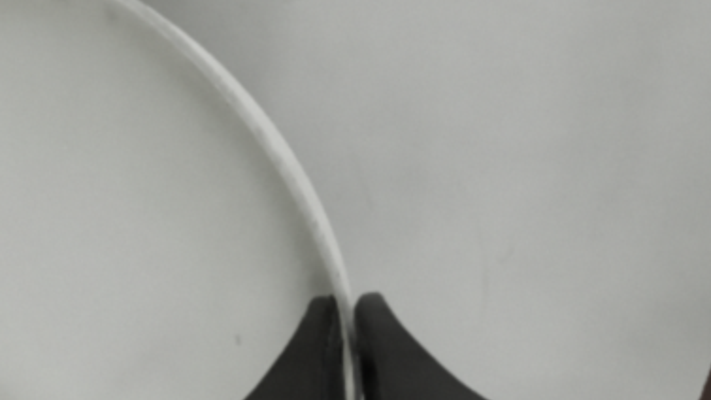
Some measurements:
The image puts the spot at <395, 250> at a depth of 20.1cm.
The z-distance from the camera to the spot at <332, 70> is 18.7cm.
Between the spot at <221, 153> and the spot at <391, 166>, the distance is 7.9cm.
